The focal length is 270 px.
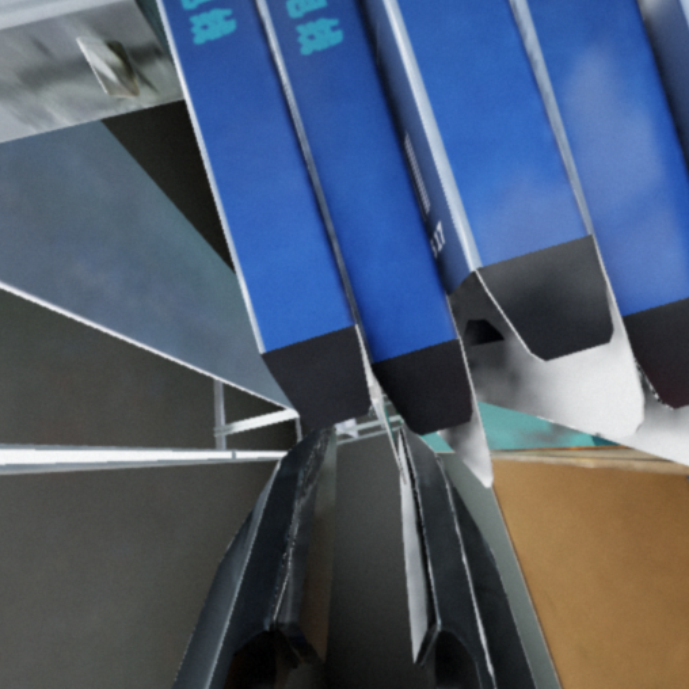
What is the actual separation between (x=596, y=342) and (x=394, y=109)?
4.9 cm

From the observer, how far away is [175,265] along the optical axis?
0.654 metres

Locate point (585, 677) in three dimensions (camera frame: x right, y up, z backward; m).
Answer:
(0.375, -0.514, -0.340)

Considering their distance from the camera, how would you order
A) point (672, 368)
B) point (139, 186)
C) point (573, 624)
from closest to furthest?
point (672, 368) < point (573, 624) < point (139, 186)

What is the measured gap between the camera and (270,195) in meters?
0.047

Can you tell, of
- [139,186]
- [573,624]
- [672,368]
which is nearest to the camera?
[672,368]

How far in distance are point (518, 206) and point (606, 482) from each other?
0.653 meters

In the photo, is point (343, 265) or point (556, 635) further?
point (556, 635)

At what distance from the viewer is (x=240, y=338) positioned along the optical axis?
34.11 inches

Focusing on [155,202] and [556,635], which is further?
[155,202]

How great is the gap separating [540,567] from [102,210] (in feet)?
3.068

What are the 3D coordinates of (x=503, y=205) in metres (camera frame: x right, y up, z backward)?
(0.022, 0.018, -0.035)

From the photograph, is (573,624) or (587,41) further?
(573,624)

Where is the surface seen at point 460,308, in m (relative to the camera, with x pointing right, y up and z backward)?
(0.039, 0.011, -0.084)

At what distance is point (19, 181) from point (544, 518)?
2.955 feet

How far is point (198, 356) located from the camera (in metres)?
0.638

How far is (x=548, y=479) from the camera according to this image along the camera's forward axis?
44.3cm

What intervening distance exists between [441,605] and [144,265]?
0.664 metres

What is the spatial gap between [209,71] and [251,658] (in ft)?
0.306

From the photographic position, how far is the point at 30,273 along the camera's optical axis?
372 millimetres

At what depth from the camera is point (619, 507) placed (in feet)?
1.317

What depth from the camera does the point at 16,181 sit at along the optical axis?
392 millimetres

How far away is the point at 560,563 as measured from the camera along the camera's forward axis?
0.396 metres
